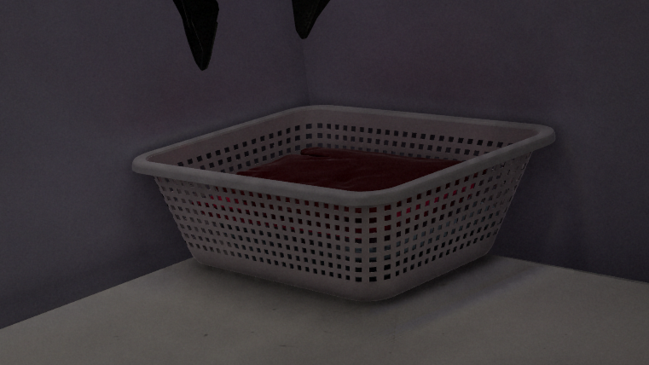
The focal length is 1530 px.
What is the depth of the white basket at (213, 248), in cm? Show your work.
Physical span ~ 33.3 cm
Edge pixels: (157, 185), (504, 217)
Span in pixels = sqrt((504 - 157)**2 + (217 - 185)**2) = 348 px
Distance from the camera = focal length * physical span / span in pixels = 1530 * 33.3 / 348 = 146.4 cm
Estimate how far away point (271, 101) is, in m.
1.645
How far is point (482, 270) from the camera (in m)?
1.398
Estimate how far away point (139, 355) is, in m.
1.297
